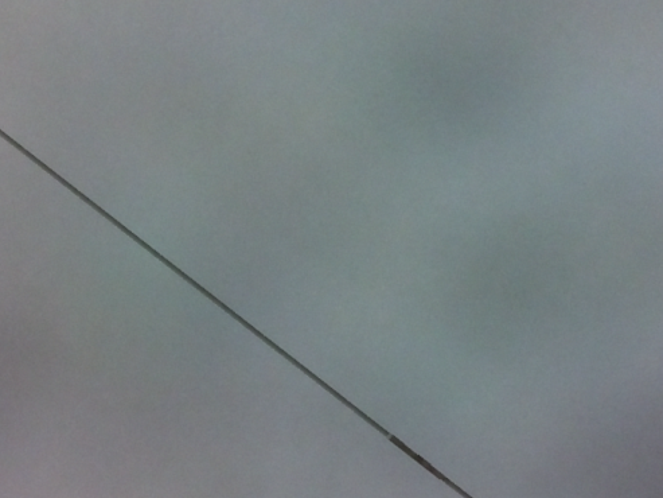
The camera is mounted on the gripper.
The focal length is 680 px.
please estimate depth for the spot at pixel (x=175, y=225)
Approx. 16.9 inches.
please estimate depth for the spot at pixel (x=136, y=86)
Approx. 16.0 inches.
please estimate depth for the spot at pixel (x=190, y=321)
Approx. 17.6 inches.
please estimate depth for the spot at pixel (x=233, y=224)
Approx. 16.4 inches.
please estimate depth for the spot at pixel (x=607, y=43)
Approx. 13.2 inches.
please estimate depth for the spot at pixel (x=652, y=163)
Approx. 13.6 inches.
